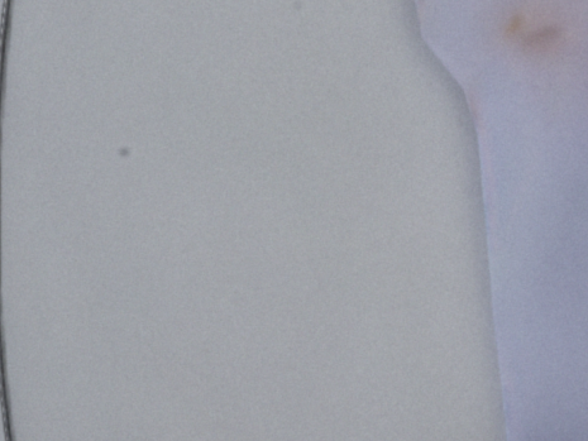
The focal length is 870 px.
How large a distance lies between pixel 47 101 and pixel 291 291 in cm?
5.9

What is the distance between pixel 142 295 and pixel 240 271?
0.02m

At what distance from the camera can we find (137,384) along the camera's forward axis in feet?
0.57

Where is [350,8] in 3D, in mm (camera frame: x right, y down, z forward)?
(10, -39, 159)

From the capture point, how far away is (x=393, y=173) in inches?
6.47

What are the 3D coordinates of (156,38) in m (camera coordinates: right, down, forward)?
(-0.025, -0.034, 0.160)

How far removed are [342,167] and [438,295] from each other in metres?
0.03

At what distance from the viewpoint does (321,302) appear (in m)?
0.17

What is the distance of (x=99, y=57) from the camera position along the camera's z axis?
16.1cm

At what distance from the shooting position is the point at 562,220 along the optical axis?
0.16 meters

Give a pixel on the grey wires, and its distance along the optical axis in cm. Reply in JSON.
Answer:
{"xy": [3, 38], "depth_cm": 16.0}

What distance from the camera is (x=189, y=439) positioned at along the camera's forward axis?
17.5 cm

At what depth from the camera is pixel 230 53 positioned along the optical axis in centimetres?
16.1

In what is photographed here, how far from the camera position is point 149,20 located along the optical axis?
16.0 cm

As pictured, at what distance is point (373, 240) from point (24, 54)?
0.07 m
